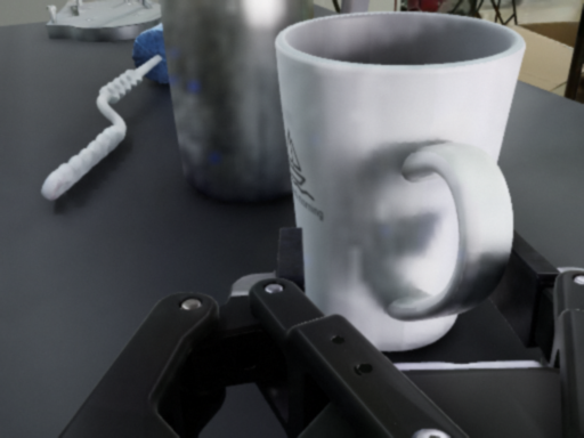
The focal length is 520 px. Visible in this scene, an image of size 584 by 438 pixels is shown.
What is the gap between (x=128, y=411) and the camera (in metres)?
0.085

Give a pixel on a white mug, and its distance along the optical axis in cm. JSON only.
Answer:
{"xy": [367, 213], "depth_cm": 18.2}

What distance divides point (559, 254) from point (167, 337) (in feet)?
0.792

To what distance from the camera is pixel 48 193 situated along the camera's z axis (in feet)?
1.071

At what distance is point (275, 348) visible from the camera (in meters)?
0.120

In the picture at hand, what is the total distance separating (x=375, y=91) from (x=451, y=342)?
0.125 meters

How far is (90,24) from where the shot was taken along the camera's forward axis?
2.422 feet

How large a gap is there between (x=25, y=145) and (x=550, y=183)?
39.8cm

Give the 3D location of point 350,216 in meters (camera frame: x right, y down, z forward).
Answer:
(0.021, -0.001, 0.185)

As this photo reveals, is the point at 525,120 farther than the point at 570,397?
Yes

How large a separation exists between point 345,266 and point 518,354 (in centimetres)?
8.7

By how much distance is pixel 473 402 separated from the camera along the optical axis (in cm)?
8.9

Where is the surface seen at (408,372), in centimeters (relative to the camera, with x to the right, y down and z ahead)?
(2.2, 2.8, 9.6)

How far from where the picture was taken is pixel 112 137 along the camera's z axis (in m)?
0.393

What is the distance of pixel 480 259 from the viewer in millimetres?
141

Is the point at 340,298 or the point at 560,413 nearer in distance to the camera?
the point at 560,413

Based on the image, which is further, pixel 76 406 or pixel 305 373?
pixel 76 406

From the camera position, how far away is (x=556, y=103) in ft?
1.542
